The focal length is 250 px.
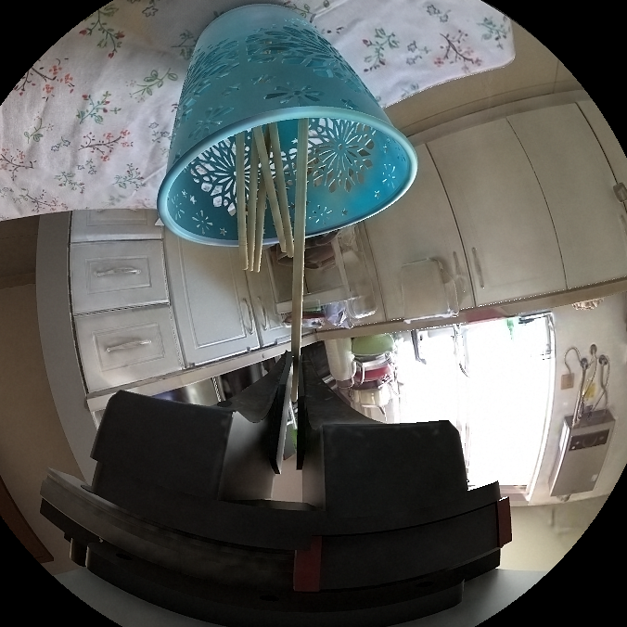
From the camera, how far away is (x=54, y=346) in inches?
15.48

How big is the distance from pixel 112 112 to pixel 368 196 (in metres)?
0.238

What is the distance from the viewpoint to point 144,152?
0.189m

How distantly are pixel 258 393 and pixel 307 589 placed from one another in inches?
2.69

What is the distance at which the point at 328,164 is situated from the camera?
164mm

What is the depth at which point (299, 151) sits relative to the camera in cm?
11.0

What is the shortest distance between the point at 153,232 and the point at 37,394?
4.952 feet

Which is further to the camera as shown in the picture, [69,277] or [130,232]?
[130,232]

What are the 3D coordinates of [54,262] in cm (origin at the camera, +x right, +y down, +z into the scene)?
(-71.0, -14.1, 40.6)

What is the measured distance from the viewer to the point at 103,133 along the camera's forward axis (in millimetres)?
131

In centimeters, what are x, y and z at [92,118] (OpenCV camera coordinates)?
(-19.2, -17.4, 10.6)

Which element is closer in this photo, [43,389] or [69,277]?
[69,277]

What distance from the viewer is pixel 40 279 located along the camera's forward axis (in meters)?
0.371

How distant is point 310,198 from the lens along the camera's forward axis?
0.175m

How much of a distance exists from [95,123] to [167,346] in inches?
26.32

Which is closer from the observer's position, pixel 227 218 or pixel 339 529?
pixel 339 529

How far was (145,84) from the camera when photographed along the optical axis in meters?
0.107
